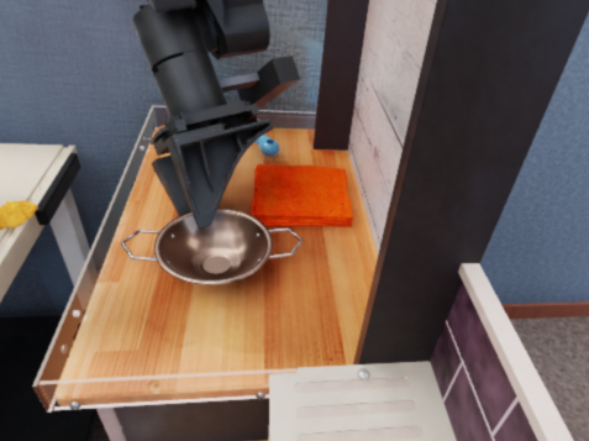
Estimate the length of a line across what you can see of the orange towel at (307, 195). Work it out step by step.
Actual span ≈ 10.8 cm
Opposite edges: (253, 194), (349, 196)
Span in pixels = √((349 − 253)² + (196 − 194)²) = 96 px
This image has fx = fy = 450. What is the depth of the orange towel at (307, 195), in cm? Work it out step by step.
Distance from the camera = focal length × actual span / span in pixels = 450 × 10.8 / 96 = 50.6 cm
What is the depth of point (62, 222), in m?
0.633
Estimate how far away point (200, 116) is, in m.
0.405
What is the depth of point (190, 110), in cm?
41.5
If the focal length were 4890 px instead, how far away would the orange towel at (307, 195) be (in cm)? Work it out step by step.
Distance from the camera = focal length × actual span / span in pixels = 4890 × 10.8 / 96 = 550.1 cm
